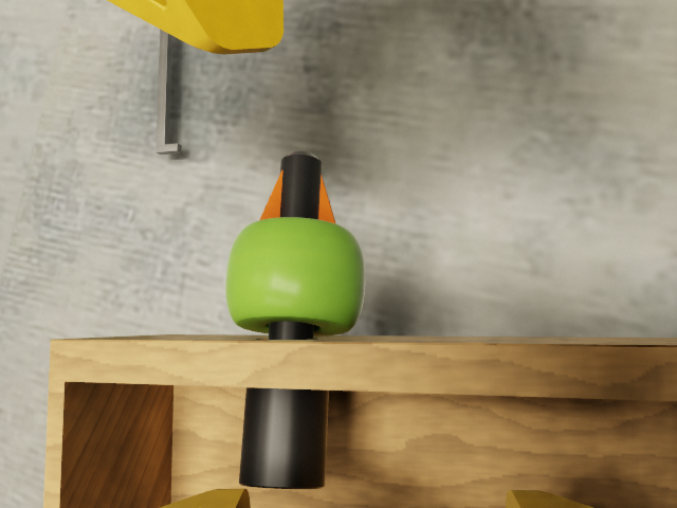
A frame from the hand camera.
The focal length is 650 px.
**Question:** From the viewpoint of this shot, is point <487, 34> under 39 centimeters away?
**Answer:** Yes.

**Question:** Checking: how far is the green bead at <324, 291> from my camera right now in cm? A rough figure will do.
**Answer:** ~12 centimeters.

**Question:** Does point <364, 309> or point <190, 403> sit farther from the camera?
**Answer:** Point <364, 309>.

**Question:** how far away is the hook at <165, 61> from the camera in this shot
(in cm) A rough figure will do.
**Answer:** ~23 centimeters.

